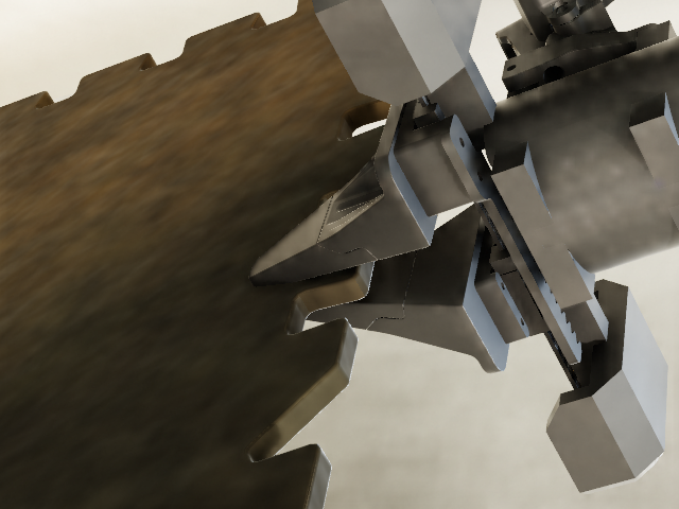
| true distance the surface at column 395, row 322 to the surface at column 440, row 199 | 46 mm |
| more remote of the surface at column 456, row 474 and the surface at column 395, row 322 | the surface at column 456, row 474 |
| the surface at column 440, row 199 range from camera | 519 mm |
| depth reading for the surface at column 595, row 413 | 539 mm |
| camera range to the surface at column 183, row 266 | 604 mm |
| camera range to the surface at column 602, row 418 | 539 mm |
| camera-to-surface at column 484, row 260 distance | 550 mm |
